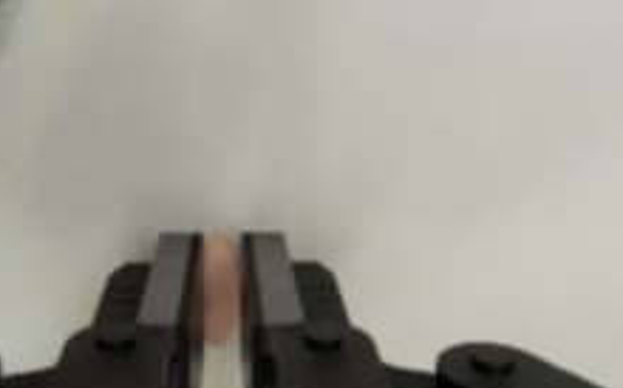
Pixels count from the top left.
- depth from camera for the surface at (230, 233)
(A) 0.48 metres (B) 0.09 metres (C) 0.27 metres (D) 0.16 metres
- (D)
- What's the range from the camera to the surface at (83, 111)?
(A) 1.05 metres (B) 0.55 metres (C) 0.29 metres (D) 0.15 metres
- (D)
- I'd like the distance from the camera to the surface at (590, 338).
(A) 0.10 metres (B) 0.17 metres (C) 0.06 metres
- (B)
- What depth would a depth sensor at the camera report for the surface at (100, 242)?
(A) 0.16 metres (B) 0.09 metres
- (A)
- distance from camera to the surface at (409, 324)?
(A) 0.03 metres (B) 0.09 metres (C) 0.05 metres (D) 0.16 metres
- (D)
- Can you tell if the surface at (465, 111) is more than 0.08 metres away from the camera?
(A) Yes (B) No
- (A)
- How far into the scene is the surface at (69, 182), counting from the camera?
(A) 0.74 metres (B) 1.62 metres (C) 0.15 metres (D) 0.34 metres
- (C)
